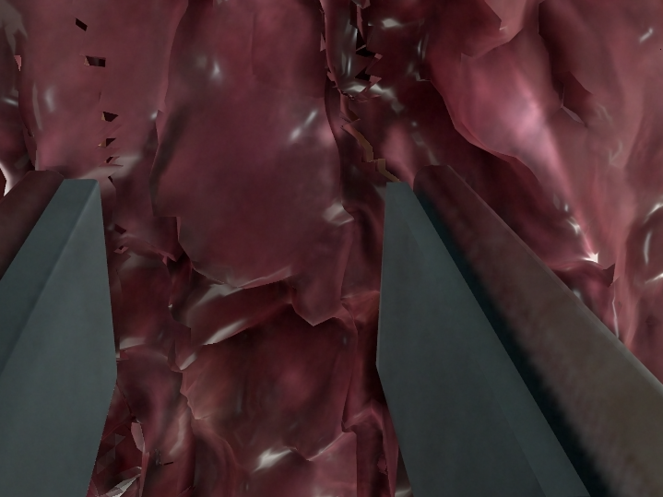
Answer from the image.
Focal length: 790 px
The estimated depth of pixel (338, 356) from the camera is 11.2 cm.
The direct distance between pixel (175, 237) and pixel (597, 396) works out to 6.0 cm.
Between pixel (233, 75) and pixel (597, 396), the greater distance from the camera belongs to pixel (233, 75).
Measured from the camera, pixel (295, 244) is 9.5 cm away.
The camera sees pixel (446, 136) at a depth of 8.9 cm.
